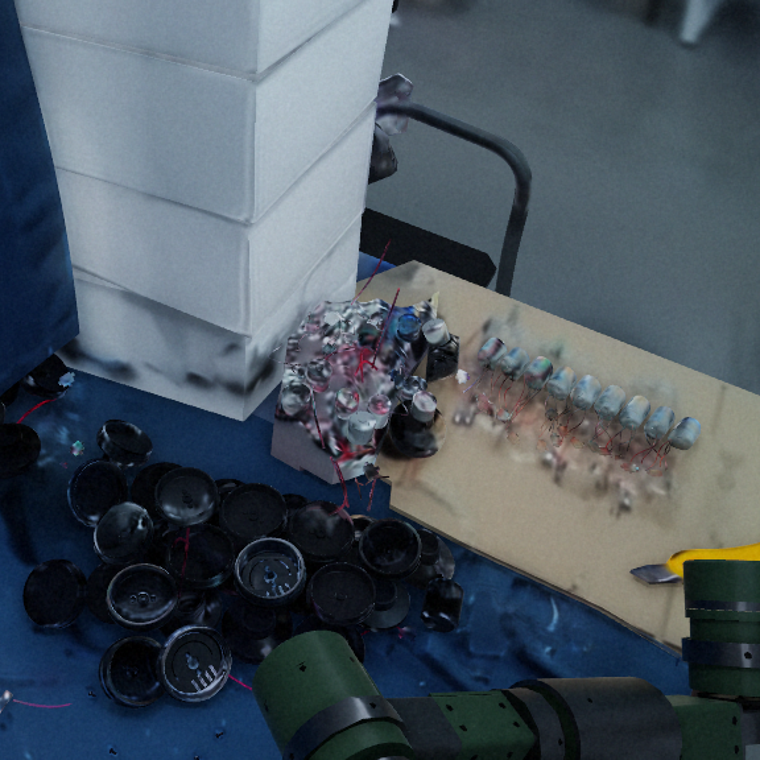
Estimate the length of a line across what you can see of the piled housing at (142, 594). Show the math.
True size ≈ 5.7 cm
Endpoints: (142, 563), (142, 632)
Apparent size = 632 − 563 = 69 px
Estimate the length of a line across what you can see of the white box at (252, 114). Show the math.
True size ≈ 28.9 cm
Endpoints: (45, 127), (365, 108)
Apparent size = √((365 − 45)² + (127 − 108)²) = 321 px
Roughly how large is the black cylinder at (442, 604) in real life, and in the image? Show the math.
True size ≈ 4.6 cm
Endpoints: (437, 631), (447, 579)
Apparent size = √((447 − 437)² + (631 − 579)²) = 53 px
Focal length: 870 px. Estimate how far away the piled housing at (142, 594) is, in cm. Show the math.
Depth = focal length × true size ÷ apparent size = 870 × 5.7 ÷ 69 = 71.9 cm
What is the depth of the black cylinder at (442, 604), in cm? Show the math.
Depth = focal length × true size ÷ apparent size = 870 × 4.6 ÷ 53 = 75.5 cm
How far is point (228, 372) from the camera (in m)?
0.864
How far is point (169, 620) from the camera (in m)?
0.731
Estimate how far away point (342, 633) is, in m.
0.726
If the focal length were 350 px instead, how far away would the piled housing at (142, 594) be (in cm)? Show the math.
Depth = focal length × true size ÷ apparent size = 350 × 5.7 ÷ 69 = 28.9 cm
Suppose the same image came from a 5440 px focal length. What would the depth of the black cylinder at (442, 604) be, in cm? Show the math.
Depth = focal length × true size ÷ apparent size = 5440 × 4.6 ÷ 53 = 472.2 cm
